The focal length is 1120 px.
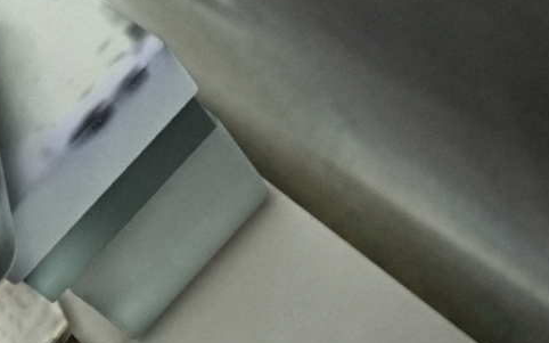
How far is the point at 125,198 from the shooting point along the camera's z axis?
483 millimetres

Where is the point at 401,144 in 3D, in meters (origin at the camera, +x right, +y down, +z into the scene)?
(0.050, -0.011, 0.453)

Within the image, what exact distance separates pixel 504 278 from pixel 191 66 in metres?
0.209

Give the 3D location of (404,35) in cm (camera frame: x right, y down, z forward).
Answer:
(4.0, -4.2, 34.9)

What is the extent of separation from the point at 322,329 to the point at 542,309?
0.322 ft

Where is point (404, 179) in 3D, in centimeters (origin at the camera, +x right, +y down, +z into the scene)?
(5.6, 0.3, 49.7)

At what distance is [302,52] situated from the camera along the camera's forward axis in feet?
1.456

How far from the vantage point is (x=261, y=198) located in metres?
0.562

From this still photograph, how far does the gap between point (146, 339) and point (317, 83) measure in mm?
168

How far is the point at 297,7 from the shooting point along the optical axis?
400 mm

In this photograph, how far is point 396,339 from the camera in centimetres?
51.1

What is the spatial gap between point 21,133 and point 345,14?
0.499ft

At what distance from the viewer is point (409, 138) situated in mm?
439

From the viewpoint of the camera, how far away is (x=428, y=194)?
0.489 metres

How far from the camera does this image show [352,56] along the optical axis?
1.322 ft

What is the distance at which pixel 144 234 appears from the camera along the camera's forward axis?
0.510m

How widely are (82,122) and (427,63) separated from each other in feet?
0.493
